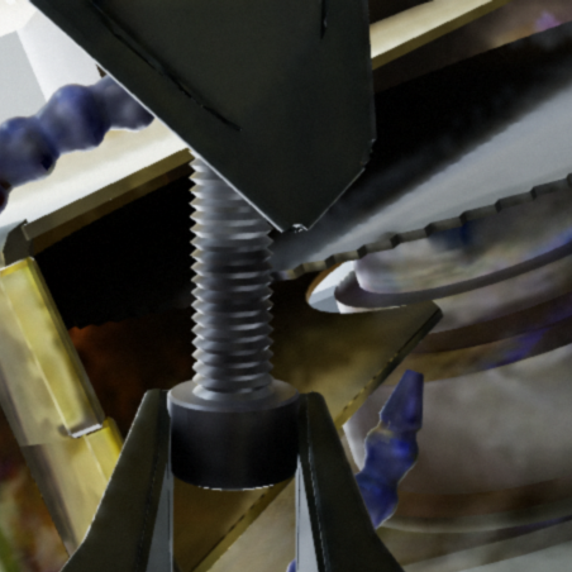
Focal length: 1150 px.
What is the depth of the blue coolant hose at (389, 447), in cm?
32.9
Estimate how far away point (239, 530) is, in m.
0.30
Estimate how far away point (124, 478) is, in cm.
12.4
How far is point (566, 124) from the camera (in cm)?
34.2
